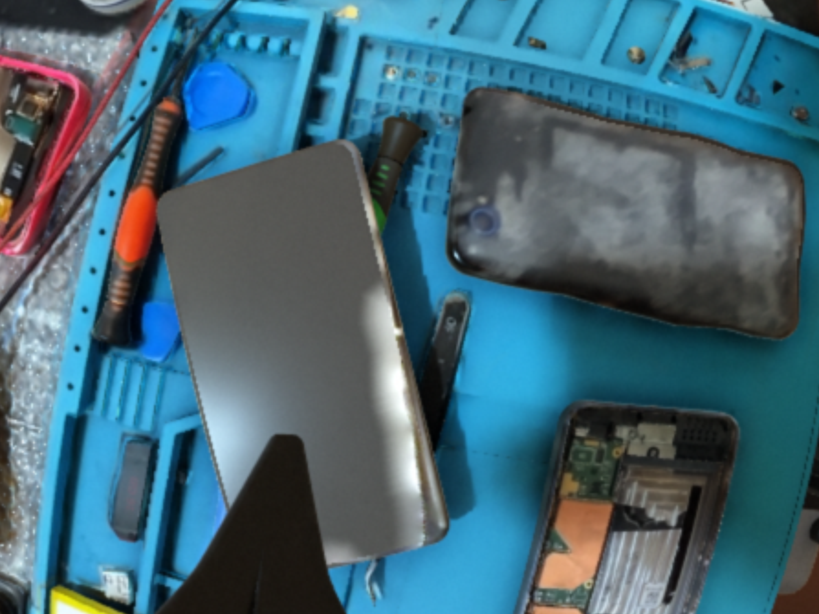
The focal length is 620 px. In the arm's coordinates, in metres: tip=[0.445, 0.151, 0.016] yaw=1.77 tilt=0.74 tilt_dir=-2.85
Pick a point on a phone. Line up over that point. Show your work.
Phone: pixel (308, 264)
Where the gripper would land: (345, 394)
Offset right in the picture ≈ -0.012 m
Offset up in the picture ≈ 0.042 m
Picture right, in the arm's axes = (cos(yaw), sin(yaw)) = (cos(1.77), sin(1.77)) = (-0.198, 0.980)
Picture up, in the arm's axes = (-sin(yaw), cos(yaw)) = (-0.980, -0.198)
Move = offset right × picture right + offset up × picture up = -0.012 × (-0.198, 0.980) + 0.042 × (-0.980, -0.198) = (-0.039, -0.020) m
New position = tip + move = (0.445, 0.151) + (-0.039, -0.020) = (0.406, 0.131) m
Length of the move = √((-0.039)² + (-0.020)²) = 0.044 m
Already lined up (within 0.02 m)? 0.044 ≥ 0.02, so no
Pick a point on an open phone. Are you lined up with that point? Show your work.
Open phone: pixel (667, 514)
Where the gripper would land: (345, 394)
Offset right in the picture ≈ 0.118 m
Offset up in the picture ≈ -0.051 m
Picture right, in the arm's axes = (cos(yaw), sin(yaw)) = (cos(1.77), sin(1.77)) = (-0.198, 0.980)
Picture up, in the arm's axes = (-sin(yaw), cos(yaw)) = (-0.980, -0.198)
Move = offset right × picture right + offset up × picture up = 0.118 × (-0.198, 0.980) + (-0.051) × (-0.980, -0.198) = (0.027, 0.126) m
New position = tip + move = (0.445, 0.151) + (0.027, 0.126) = (0.472, 0.277) m
Length of the move = √(0.027² + 0.126²) = 0.129 m
Lined up (within 0.02 m)? 0.129 ≥ 0.02, so no
